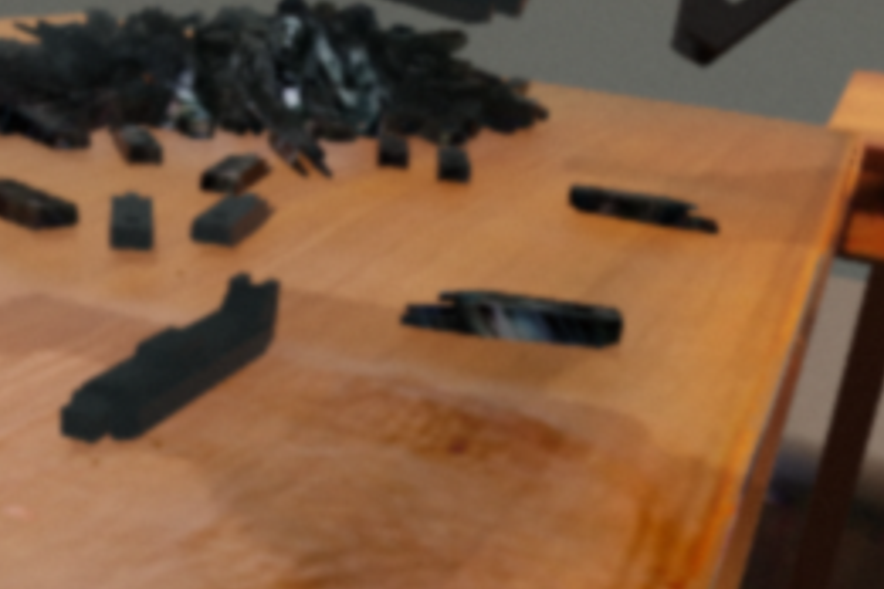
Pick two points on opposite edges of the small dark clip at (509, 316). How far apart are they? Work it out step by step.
Physical span ≈ 5.8 cm
Endpoints: (406, 306), (623, 328)
Span in pixels = √((623 − 406)² + (328 − 306)²) = 218 px
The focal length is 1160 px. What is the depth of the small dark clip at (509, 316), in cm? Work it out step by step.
Distance = focal length × physical span ÷ span in pixels = 1160 × 5.8 ÷ 218 = 30.9 cm
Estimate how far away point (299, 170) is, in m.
0.466
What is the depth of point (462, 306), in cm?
30.4
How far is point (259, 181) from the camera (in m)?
0.445
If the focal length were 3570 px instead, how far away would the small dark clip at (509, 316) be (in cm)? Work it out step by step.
Distance = focal length × physical span ÷ span in pixels = 3570 × 5.8 ÷ 218 = 95.0 cm
